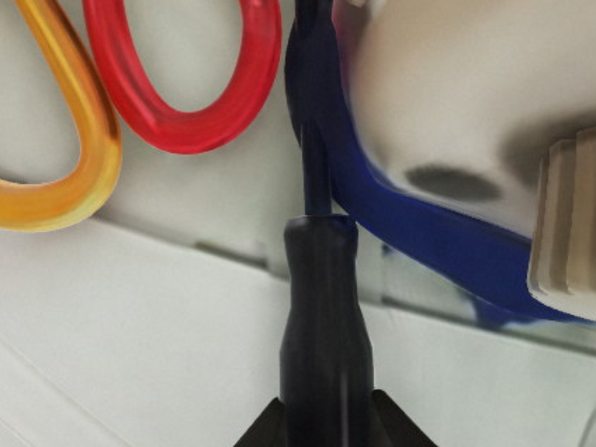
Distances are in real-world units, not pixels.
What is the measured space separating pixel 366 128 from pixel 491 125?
0.112 ft

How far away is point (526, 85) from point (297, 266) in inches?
2.58

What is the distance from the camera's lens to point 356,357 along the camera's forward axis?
99mm

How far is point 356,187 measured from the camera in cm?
10.9

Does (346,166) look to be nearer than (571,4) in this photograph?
No

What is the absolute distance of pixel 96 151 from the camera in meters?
0.09

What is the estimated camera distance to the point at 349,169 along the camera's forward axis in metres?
0.11

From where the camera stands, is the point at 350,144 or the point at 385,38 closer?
the point at 385,38

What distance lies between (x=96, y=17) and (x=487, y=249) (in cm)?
11.5

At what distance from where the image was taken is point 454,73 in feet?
0.20

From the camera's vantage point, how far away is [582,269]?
0.141 feet

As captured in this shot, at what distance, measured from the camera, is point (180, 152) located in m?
0.10

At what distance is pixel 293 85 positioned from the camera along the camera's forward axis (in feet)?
0.36

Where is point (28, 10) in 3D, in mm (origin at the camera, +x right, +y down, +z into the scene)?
(-66, -51, 92)

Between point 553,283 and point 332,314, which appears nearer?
point 553,283

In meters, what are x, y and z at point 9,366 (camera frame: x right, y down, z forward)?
(-0.068, 0.034, 0.092)

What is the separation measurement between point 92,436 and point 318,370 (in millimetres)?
57

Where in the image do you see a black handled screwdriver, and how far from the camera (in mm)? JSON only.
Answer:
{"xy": [319, 311], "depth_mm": 101}
